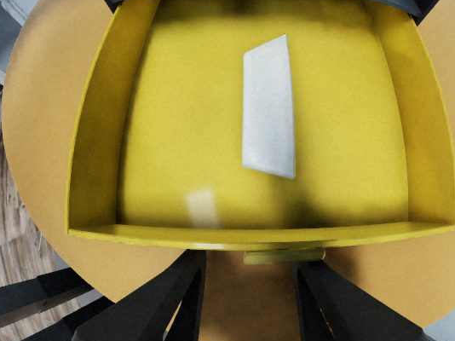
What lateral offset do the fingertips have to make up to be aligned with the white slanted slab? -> 1.5 cm to the right.
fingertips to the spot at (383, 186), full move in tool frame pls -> 8.5 cm to the right; 2.1 cm up; 2.6 cm forward.
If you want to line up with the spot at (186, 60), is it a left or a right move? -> Left.
